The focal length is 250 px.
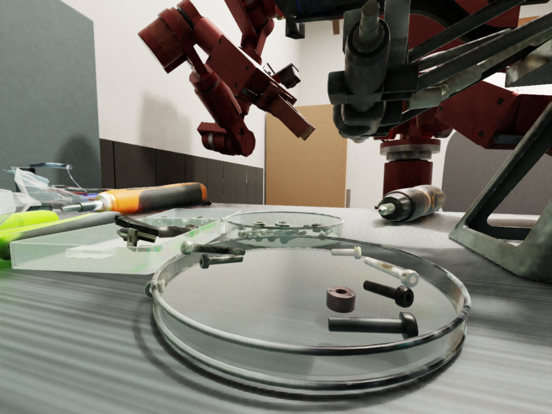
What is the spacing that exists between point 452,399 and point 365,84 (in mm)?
88

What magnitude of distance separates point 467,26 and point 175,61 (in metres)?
0.474

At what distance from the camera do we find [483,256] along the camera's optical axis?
0.123 metres

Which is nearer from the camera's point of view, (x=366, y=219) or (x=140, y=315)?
(x=140, y=315)

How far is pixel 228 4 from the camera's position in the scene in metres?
0.569

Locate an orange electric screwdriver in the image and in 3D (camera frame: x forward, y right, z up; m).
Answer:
(190, 197), at (0.325, -0.110, 0.012)

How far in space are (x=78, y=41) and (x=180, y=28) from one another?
19.4 cm

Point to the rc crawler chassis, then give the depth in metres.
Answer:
(365, 36), 0.068 metres

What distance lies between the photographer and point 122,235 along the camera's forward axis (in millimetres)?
124

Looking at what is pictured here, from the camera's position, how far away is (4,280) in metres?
0.087

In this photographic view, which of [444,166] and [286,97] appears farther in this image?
[444,166]

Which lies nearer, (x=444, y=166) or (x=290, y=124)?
(x=290, y=124)

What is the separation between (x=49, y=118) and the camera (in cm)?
40.6

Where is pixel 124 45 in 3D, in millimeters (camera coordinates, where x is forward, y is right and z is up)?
(559, -334, 355)

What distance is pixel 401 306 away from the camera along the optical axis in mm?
64

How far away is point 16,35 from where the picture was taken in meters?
0.362

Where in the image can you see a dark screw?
(203,260)

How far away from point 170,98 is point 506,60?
29.10 inches

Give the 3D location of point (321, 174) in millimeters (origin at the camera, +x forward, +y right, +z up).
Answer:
(1389, 249, 178)

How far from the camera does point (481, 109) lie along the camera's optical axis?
20.8 centimetres
